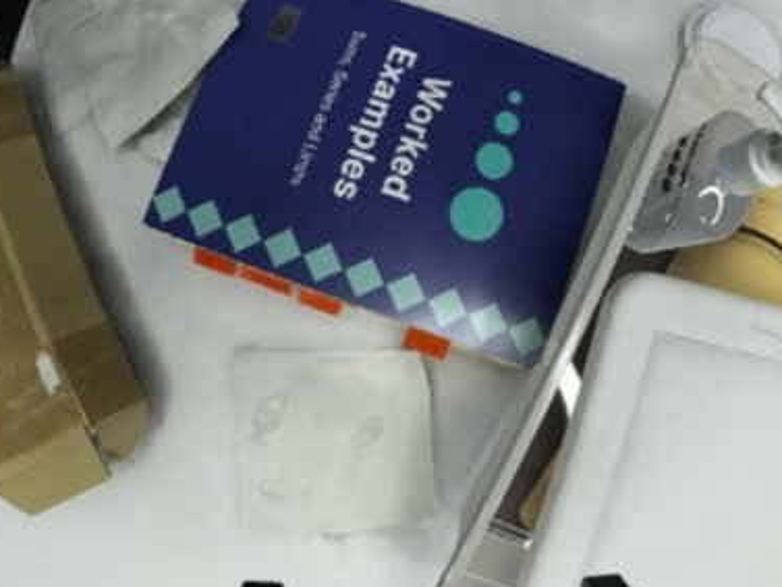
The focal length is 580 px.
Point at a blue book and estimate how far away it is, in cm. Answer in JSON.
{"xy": [320, 131], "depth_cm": 32.1}
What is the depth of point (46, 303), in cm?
30.1
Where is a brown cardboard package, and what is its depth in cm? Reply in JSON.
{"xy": [44, 301], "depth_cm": 30.0}
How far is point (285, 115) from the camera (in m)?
0.321
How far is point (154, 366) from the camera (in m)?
0.359
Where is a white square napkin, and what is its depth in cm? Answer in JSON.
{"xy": [301, 463], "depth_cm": 35.6}
